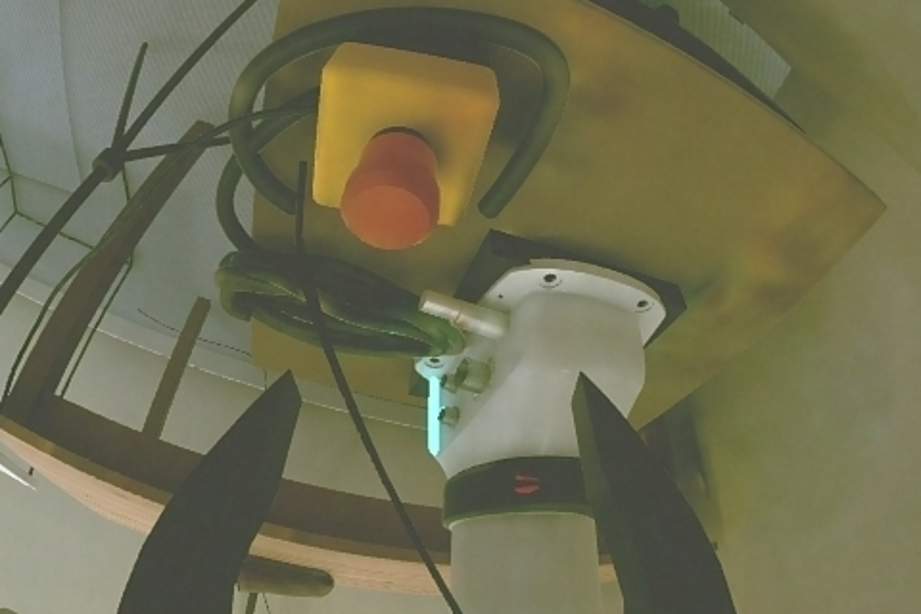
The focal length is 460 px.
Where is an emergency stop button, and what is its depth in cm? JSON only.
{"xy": [386, 156], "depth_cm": 16.1}
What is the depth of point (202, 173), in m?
0.964
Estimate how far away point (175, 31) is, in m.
0.722
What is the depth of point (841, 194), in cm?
27.6
